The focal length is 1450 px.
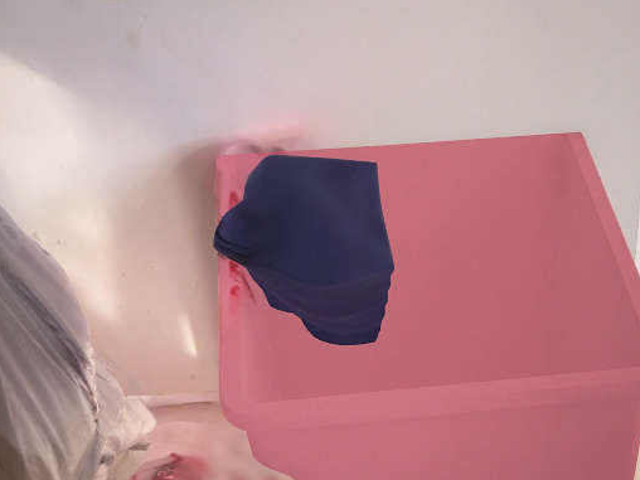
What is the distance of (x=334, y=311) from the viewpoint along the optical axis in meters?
1.218

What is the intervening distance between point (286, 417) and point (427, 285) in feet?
1.233

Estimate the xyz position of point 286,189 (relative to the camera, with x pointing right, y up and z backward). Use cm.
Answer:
(-2.6, 4.0, -114.7)

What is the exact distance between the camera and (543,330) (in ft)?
4.595

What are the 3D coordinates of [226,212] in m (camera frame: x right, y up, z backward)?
(-0.077, 0.023, -1.196)

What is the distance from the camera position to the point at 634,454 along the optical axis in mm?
1097

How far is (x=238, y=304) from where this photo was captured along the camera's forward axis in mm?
1110

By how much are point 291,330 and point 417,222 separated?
168 millimetres

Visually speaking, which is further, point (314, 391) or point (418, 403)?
point (314, 391)

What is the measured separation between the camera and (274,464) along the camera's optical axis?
1.065 metres

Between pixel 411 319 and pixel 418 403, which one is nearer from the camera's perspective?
pixel 418 403

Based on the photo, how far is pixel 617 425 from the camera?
1.069 metres

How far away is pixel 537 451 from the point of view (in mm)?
1082

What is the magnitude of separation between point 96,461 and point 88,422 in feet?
0.488

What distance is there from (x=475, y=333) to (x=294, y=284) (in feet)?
1.084

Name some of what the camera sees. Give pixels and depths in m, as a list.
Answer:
- navy fabric (344, 246): 1.117 m

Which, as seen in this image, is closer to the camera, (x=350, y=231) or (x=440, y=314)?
(x=350, y=231)

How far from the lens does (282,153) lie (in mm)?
1262
